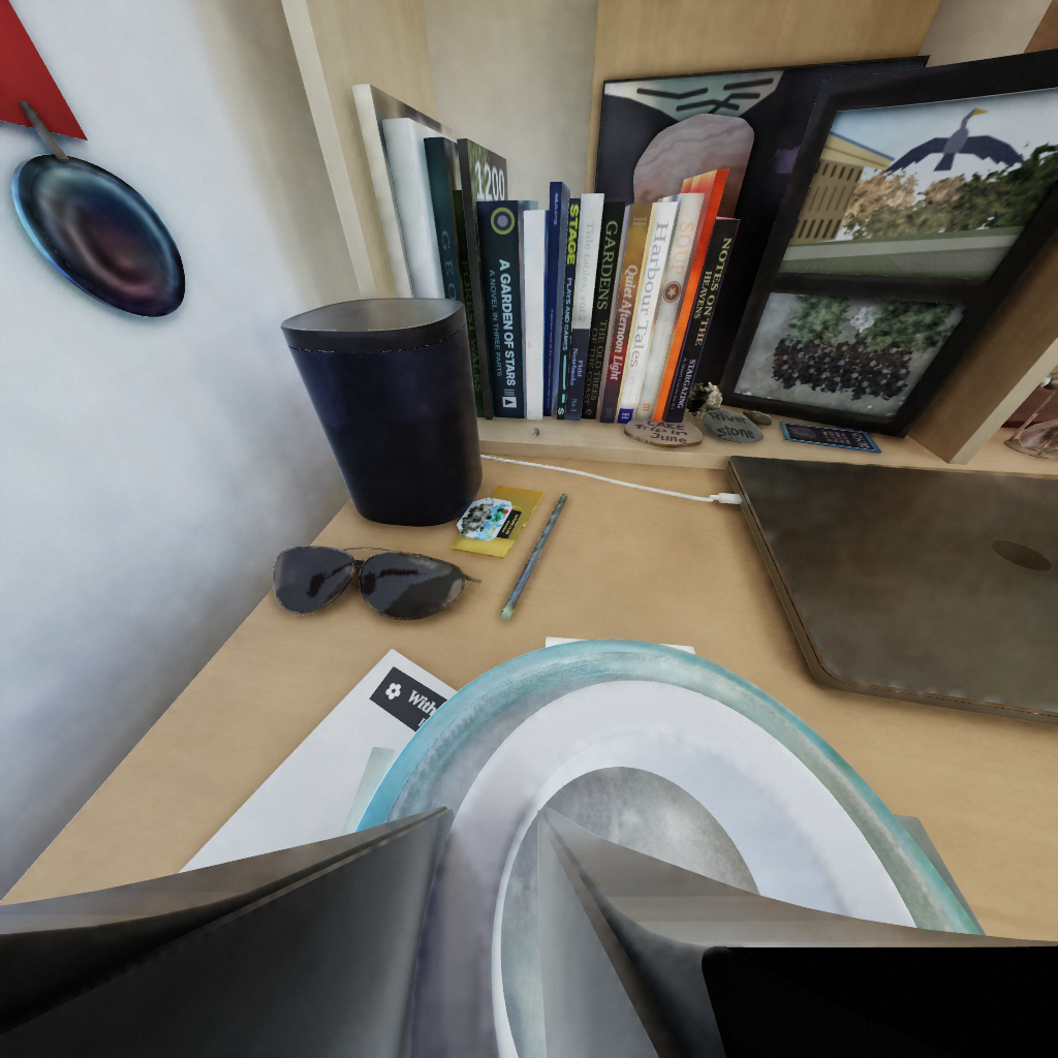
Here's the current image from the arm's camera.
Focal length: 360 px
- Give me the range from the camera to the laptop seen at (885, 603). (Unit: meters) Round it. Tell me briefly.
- In camera coordinates, the laptop seen at (885, 603) has a depth of 0.23 m.
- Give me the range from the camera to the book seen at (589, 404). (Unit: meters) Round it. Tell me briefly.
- In camera coordinates, the book seen at (589, 404) has a depth of 0.44 m.
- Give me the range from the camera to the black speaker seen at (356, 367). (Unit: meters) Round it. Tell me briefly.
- In camera coordinates, the black speaker seen at (356, 367) has a depth of 0.23 m.
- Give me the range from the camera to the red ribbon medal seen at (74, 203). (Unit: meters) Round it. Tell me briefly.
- In camera coordinates, the red ribbon medal seen at (74, 203) has a depth of 0.21 m.
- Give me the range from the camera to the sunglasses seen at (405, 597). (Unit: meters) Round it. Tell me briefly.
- In camera coordinates, the sunglasses seen at (405, 597) has a depth of 0.25 m.
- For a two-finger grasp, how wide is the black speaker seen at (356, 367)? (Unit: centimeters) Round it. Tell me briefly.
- To fit around the black speaker seen at (356, 367), the fingers should spread 12 cm.
